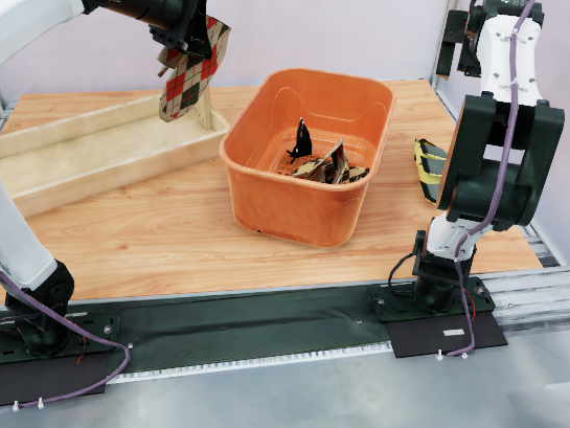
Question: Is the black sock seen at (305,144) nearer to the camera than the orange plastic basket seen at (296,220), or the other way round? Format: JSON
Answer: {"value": "orange plastic basket"}

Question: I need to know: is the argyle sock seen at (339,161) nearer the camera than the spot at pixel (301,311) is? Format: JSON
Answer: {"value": false}

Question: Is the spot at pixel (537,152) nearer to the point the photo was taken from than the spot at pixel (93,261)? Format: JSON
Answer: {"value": true}

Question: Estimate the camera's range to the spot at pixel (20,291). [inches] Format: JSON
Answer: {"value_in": 25.4}

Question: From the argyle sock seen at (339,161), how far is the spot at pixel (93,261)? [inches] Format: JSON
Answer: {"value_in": 19.7}

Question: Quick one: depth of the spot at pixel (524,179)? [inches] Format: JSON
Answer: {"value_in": 19.3}

